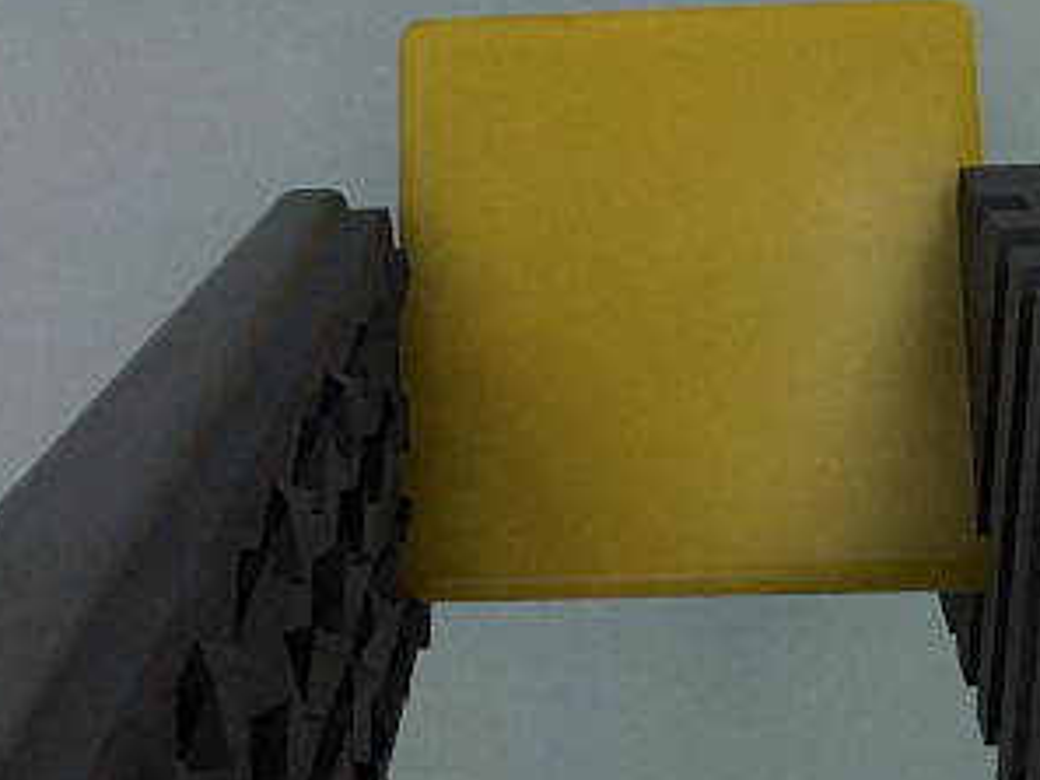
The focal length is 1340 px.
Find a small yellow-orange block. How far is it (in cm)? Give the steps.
Location: (572, 362)
Endpoints: (684, 7), (697, 597)
Apparent size = sqrt((697 - 684)^2 + (597 - 7)^2) = 590 px
Real size ≈ 2.8 cm
Depth = focal length * real size / apparent size = 1340 * 2.8 / 590 = 6.4 cm
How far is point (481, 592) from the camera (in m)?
0.06
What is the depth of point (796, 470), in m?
0.06
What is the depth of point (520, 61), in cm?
6.6
